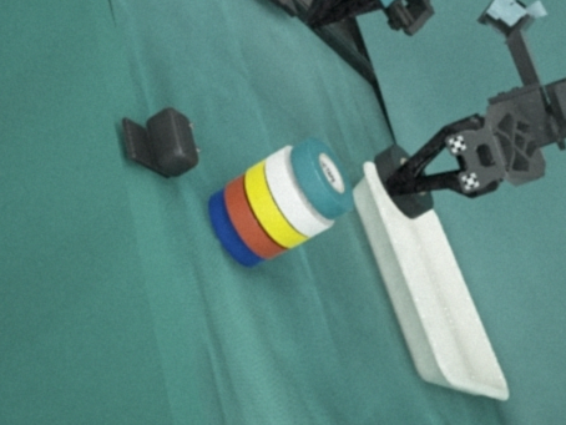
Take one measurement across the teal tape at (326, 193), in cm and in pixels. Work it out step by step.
Actual size ≈ 6.9 cm
Edges: (301, 142), (341, 215)
Size in pixels = √((341 - 301)² + (215 - 142)²) = 83 px
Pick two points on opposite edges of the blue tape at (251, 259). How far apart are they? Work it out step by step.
Actual size ≈ 7.1 cm
Edges: (212, 195), (253, 267)
Size in pixels = √((253 - 212)² + (267 - 195)²) = 83 px
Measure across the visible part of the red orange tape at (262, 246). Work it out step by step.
Actual size ≈ 7.4 cm
Edges: (230, 182), (274, 257)
Size in pixels = √((274 - 230)² + (257 - 182)²) = 87 px
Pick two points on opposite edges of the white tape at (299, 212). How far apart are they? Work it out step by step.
Actual size ≈ 7.5 cm
Edges: (273, 154), (317, 234)
Size in pixels = √((317 - 273)² + (234 - 154)²) = 91 px
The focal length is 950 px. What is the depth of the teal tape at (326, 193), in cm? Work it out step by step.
Depth = focal length · actual size / size in pixels = 950 · 6.9 / 83 = 79.0 cm
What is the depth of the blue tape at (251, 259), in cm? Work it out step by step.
Depth = focal length · actual size / size in pixels = 950 · 7.1 / 83 = 81.3 cm
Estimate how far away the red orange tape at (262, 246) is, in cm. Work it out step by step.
Depth = focal length · actual size / size in pixels = 950 · 7.4 / 87 = 80.8 cm
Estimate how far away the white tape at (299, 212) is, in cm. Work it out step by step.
Depth = focal length · actual size / size in pixels = 950 · 7.5 / 91 = 78.3 cm
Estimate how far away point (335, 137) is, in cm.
123.7
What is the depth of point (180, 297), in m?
0.691
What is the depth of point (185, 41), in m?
0.943
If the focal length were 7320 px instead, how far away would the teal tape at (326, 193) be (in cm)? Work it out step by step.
Depth = focal length · actual size / size in pixels = 7320 · 6.9 / 83 = 608.5 cm
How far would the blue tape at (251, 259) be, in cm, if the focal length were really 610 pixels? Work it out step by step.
Depth = focal length · actual size / size in pixels = 610 · 7.1 / 83 = 52.2 cm
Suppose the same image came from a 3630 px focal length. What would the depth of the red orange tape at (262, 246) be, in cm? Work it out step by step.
Depth = focal length · actual size / size in pixels = 3630 · 7.4 / 87 = 308.8 cm
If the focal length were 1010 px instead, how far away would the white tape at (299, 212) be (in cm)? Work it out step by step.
Depth = focal length · actual size / size in pixels = 1010 · 7.5 / 91 = 83.2 cm
